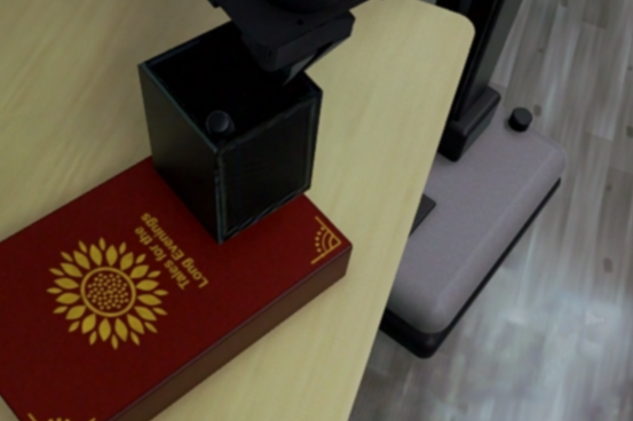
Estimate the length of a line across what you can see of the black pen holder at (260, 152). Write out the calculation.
Actual size: about 14.8 cm
Opposite edges: (184, 42), (284, 204)
Size in the image = sqrt((284 - 184)^2 + (204 - 42)^2) = 190 px
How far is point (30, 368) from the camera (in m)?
0.586
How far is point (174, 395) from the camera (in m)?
0.633
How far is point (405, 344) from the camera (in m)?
1.409
